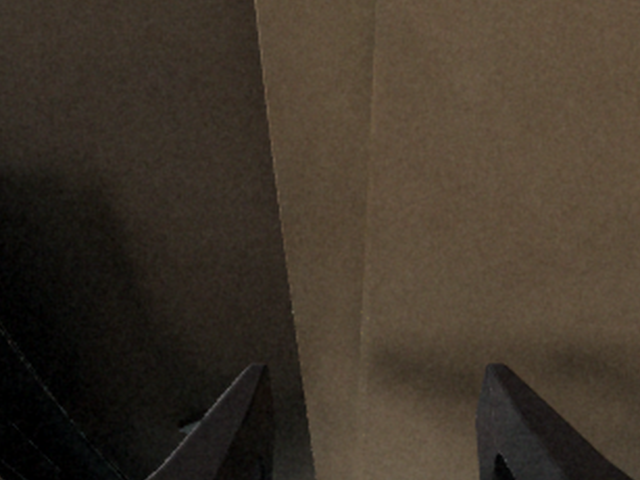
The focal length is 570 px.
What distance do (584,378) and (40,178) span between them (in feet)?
0.473

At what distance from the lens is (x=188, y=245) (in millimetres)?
157

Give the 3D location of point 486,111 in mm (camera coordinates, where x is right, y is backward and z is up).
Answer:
(20, -68, 16)

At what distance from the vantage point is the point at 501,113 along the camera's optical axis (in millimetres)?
68

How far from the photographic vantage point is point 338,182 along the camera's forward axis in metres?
0.079

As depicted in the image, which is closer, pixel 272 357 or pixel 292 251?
pixel 292 251

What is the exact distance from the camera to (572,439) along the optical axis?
0.061m

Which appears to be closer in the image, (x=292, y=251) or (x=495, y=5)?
(x=495, y=5)

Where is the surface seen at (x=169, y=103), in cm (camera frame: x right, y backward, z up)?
(-3.4, -12.3, 3.1)

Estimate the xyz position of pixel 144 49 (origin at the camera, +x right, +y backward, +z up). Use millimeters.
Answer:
(-37, -113, 41)

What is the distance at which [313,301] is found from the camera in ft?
0.327

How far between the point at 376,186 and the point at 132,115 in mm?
73

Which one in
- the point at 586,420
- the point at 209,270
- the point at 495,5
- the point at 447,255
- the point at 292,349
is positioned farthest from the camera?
the point at 292,349

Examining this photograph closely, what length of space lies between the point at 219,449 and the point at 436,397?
0.239ft

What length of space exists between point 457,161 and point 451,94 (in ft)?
0.035

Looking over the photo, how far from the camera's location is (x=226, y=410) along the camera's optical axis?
7.2 centimetres

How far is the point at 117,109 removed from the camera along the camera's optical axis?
12.4 centimetres

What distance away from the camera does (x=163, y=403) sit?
229mm

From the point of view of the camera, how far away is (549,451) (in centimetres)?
5.9

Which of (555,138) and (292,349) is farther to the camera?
(292,349)

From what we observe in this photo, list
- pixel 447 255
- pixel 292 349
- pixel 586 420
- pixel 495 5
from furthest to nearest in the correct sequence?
pixel 292 349
pixel 586 420
pixel 447 255
pixel 495 5

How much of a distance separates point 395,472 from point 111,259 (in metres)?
0.107

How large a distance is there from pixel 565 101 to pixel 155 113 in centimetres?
9.1
